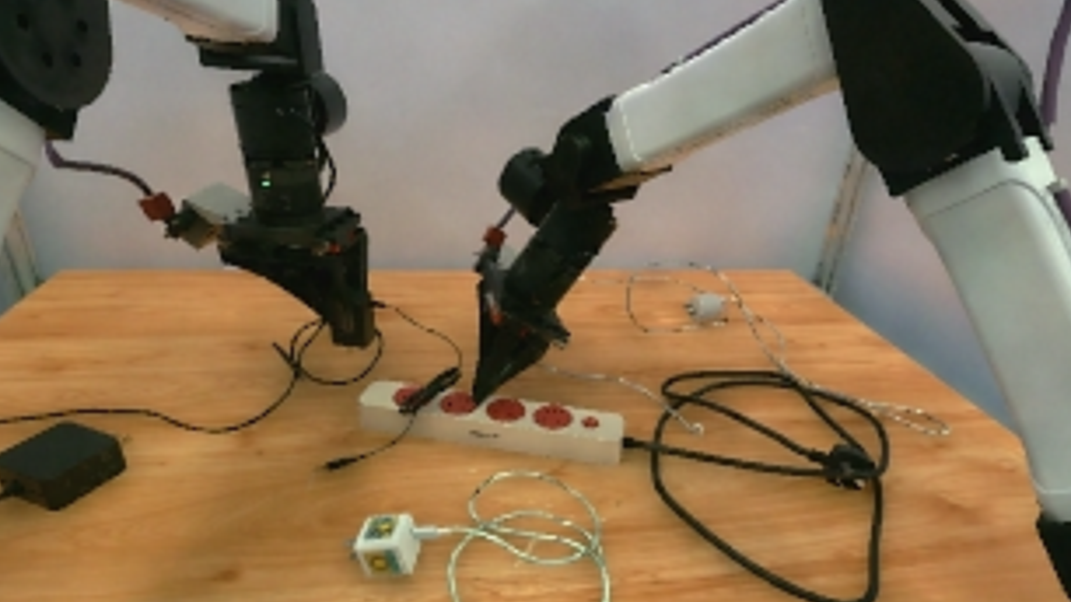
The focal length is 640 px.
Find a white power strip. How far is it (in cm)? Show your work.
Pixel: (516, 414)
Endpoints: (360, 403), (632, 442)
Size in the image = √((632 − 360)² + (442 − 403)²) = 275 px
Actual size ≈ 25.5 cm
Distance = focal length × actual size / size in the image = 640 × 25.5 / 275 = 59.3 cm
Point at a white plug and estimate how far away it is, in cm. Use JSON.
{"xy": [390, 551], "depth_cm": 43.3}
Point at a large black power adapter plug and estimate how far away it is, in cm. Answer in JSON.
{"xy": [36, 477], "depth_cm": 47.0}
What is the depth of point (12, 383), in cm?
62.6
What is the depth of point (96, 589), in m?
0.425
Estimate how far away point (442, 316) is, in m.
0.833
